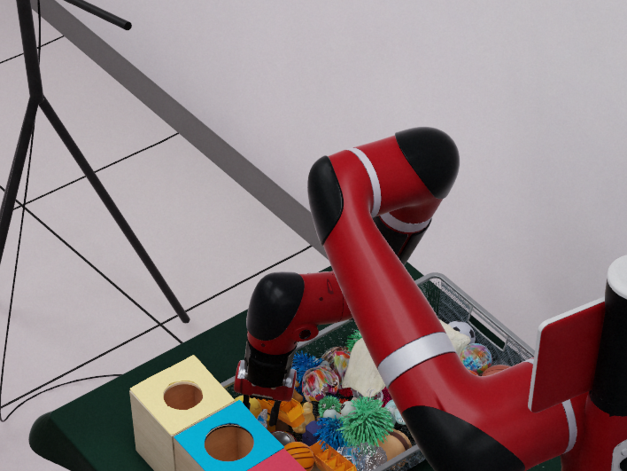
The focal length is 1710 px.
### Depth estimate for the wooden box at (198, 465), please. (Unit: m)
2.73 m

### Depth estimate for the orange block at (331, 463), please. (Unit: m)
2.84 m

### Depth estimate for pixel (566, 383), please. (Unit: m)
2.19 m

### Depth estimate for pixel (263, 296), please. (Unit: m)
2.72 m

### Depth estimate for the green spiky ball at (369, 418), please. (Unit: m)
2.86 m

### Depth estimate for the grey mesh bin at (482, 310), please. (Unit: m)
3.10 m

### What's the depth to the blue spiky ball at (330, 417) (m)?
2.90 m

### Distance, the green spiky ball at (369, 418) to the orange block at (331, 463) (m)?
0.10 m

